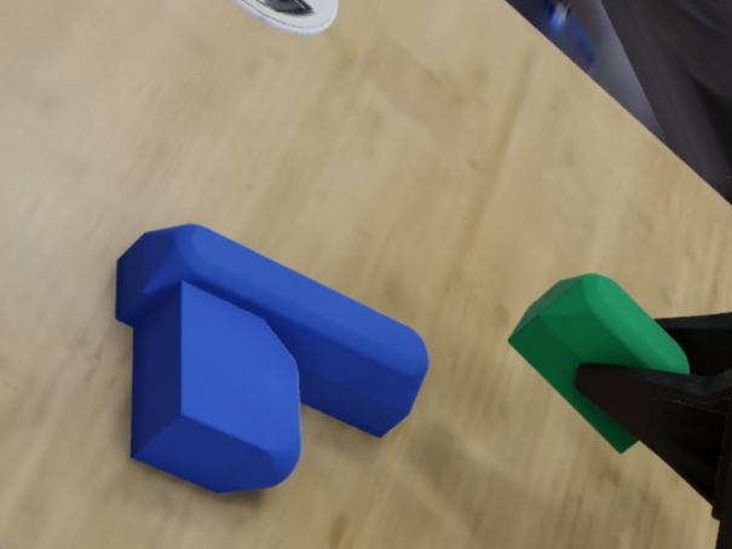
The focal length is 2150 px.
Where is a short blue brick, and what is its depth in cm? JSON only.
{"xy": [192, 358], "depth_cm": 77.6}
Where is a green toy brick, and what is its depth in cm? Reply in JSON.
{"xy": [587, 315], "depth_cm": 82.6}
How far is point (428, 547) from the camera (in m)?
0.86
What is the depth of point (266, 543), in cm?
79.4
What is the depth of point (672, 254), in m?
1.14
